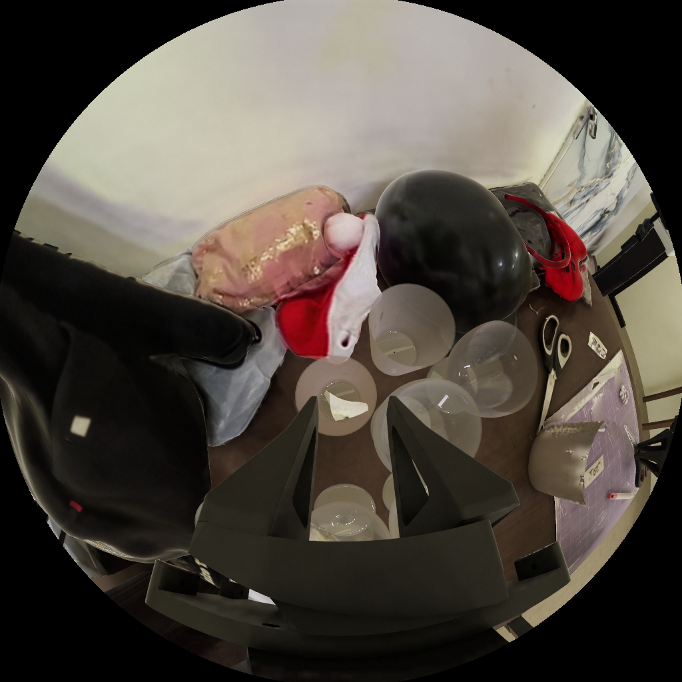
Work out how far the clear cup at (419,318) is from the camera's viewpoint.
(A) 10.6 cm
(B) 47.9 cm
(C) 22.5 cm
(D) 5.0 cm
C
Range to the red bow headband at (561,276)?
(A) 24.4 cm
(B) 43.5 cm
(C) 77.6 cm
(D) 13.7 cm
A
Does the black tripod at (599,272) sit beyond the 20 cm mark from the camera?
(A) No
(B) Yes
B
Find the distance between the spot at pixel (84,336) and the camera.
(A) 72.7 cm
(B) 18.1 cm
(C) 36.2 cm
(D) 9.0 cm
D
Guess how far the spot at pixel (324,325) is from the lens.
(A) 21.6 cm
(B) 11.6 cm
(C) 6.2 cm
A
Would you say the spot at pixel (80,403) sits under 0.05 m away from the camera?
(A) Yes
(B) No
B
